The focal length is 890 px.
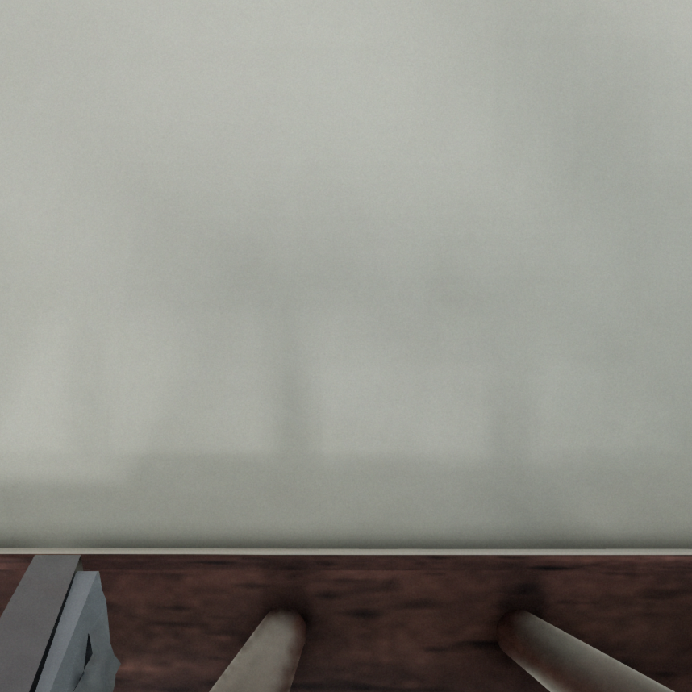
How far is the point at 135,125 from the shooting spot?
7.01 inches

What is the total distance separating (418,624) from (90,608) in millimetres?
73

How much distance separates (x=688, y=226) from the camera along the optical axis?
0.176 m

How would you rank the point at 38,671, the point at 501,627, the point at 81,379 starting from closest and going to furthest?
the point at 38,671, the point at 501,627, the point at 81,379

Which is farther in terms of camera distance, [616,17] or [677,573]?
[616,17]

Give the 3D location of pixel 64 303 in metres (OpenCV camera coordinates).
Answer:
(-0.054, -0.008, 0.171)

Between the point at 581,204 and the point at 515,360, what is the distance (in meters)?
0.034

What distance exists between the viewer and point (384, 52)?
18.2 centimetres

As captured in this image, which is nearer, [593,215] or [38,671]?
[38,671]

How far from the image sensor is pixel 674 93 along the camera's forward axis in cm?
18.1

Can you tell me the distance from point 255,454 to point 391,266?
0.147 ft

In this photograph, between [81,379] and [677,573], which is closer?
[677,573]

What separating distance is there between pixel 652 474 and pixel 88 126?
0.423 ft

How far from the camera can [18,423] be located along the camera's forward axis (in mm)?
167

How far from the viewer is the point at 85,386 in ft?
0.554

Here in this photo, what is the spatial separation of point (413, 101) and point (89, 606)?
5.05 inches

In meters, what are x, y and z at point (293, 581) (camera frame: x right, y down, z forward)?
(-0.008, 0.038, 0.144)

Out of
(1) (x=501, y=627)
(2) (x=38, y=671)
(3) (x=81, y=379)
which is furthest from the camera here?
(3) (x=81, y=379)

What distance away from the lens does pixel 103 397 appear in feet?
0.553

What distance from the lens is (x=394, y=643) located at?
14.2 centimetres

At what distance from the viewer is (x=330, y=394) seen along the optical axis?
16.9 cm

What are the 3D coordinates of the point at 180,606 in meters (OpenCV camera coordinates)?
(-0.026, 0.041, 0.143)

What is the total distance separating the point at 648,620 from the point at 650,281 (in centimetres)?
6.5
